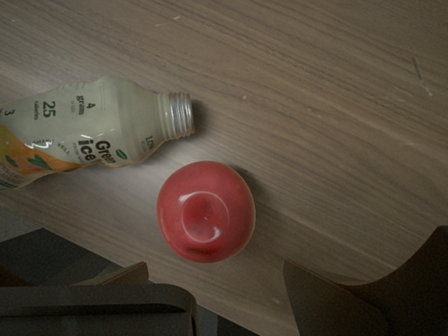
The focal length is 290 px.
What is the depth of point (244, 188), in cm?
21.1
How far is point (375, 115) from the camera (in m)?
0.262
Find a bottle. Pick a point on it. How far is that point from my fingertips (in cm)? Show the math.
Where the fingertips would meet: pixel (216, 266), depth ≈ 15.8 cm
Bottle: pixel (29, 130), depth ≈ 20.0 cm
Forward = object depth - fingertip depth = 20.0 - 15.8 = 4.2 cm
Right of the fingertips ≈ -12.9 cm
Down from the fingertips ≈ -7.9 cm
Total distance = √(forward² + right² + down²) = √(4.2² + (-12.9)² + (-7.9)²) = 15.7 cm
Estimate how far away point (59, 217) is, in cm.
26.5
